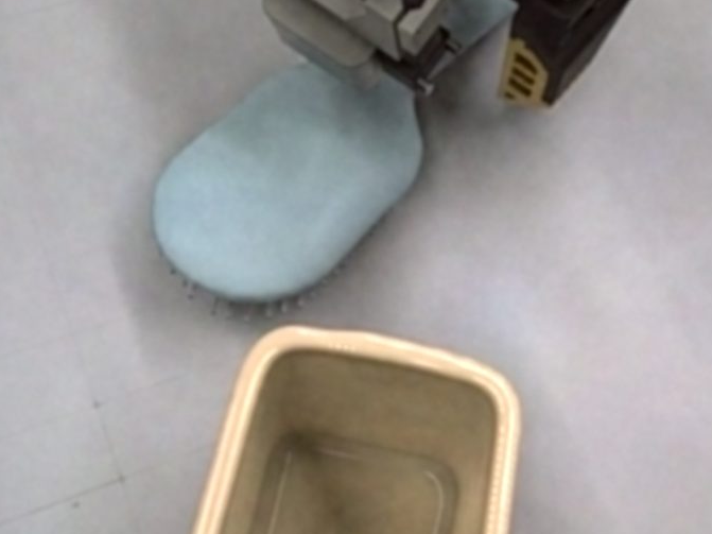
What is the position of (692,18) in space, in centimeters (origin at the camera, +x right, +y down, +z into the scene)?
(16.4, -12.1, 47.0)

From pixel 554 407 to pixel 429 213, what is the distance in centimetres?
9.7

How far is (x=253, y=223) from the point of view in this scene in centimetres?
35.8

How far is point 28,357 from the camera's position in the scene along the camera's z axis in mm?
384

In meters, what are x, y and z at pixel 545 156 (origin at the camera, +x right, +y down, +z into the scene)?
(0.084, -0.049, 0.433)

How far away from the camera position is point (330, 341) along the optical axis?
0.279 m

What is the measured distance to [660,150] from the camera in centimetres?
43.7

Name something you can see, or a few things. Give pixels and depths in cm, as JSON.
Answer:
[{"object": "beige square cup", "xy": [370, 520], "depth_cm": 35.8}, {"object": "light blue hairbrush", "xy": [259, 209], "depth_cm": 36.0}]

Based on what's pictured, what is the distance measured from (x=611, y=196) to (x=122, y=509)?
0.235 m

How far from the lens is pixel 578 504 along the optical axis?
368mm

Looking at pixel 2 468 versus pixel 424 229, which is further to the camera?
pixel 424 229

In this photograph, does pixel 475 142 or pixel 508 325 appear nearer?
pixel 508 325

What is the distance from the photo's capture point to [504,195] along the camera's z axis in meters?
0.424

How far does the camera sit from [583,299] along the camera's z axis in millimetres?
404

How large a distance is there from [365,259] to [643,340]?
119mm

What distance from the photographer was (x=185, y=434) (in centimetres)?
37.4

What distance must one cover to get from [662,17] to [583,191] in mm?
110
